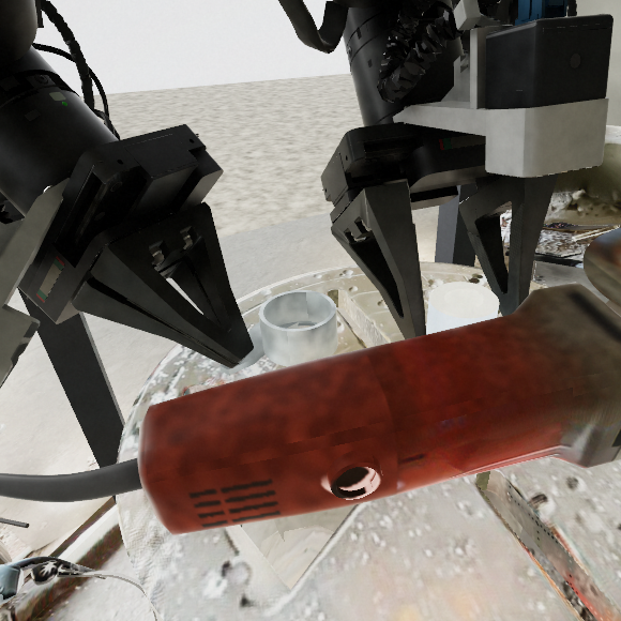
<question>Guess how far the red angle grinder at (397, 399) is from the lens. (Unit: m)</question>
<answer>0.169 m</answer>
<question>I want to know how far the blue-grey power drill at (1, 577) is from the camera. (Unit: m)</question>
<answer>0.513 m</answer>
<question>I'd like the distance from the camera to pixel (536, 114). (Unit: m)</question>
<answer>0.160 m</answer>
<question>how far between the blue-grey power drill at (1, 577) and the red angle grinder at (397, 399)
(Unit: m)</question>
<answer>0.530 m</answer>
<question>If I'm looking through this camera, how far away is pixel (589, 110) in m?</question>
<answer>0.164 m</answer>
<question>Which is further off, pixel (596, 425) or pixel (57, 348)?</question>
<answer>Pixel (57, 348)</answer>
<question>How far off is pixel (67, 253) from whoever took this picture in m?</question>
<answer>0.238 m</answer>
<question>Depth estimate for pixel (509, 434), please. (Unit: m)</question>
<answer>0.179 m</answer>
